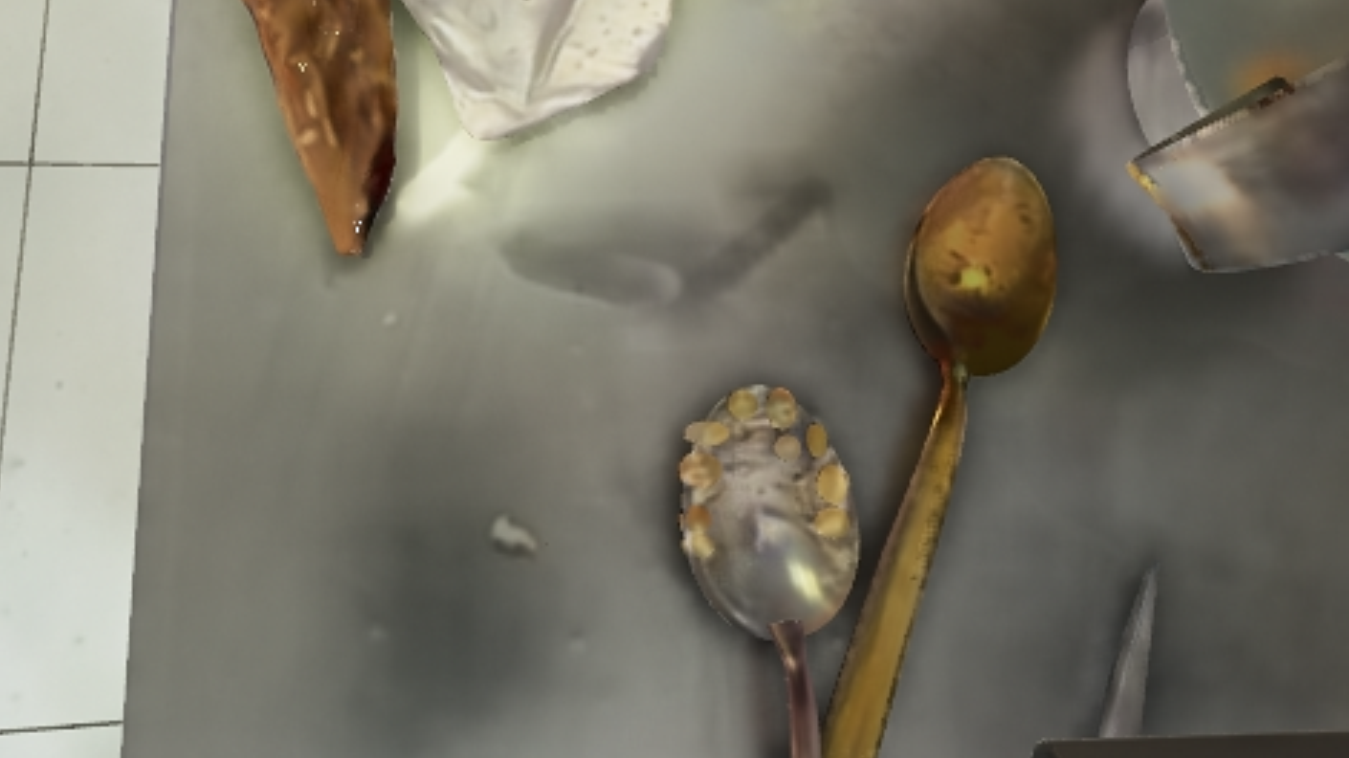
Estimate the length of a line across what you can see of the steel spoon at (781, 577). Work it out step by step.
Actual span ≈ 4.3 cm
Endpoints: (694, 577), (854, 577)
Span in the image = 854 − 694 = 160 px
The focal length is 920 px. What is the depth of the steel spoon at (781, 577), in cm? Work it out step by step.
Depth = focal length × actual span / span in the image = 920 × 4.3 / 160 = 24.7 cm
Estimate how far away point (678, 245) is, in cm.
26.2
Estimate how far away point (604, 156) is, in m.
0.27
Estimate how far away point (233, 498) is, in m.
0.23
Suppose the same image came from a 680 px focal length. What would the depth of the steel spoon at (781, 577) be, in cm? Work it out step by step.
Depth = focal length × actual span / span in the image = 680 × 4.3 / 160 = 18.3 cm
